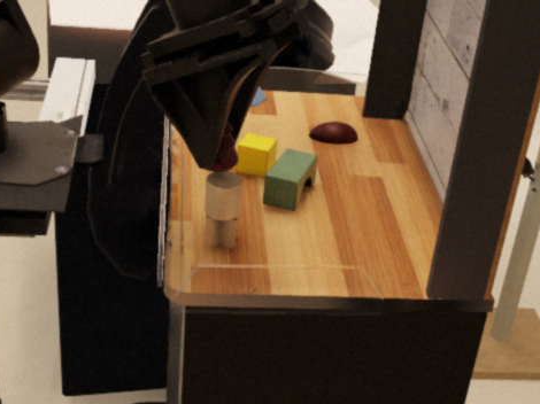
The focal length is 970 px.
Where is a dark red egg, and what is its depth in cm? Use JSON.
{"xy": [342, 131], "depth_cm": 96.5}
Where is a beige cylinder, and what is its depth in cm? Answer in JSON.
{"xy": [229, 188], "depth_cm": 74.5}
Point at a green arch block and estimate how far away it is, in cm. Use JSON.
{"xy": [286, 186], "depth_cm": 82.7}
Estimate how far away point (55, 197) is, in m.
0.772
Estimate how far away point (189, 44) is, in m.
0.668
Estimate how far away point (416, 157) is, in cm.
95.7
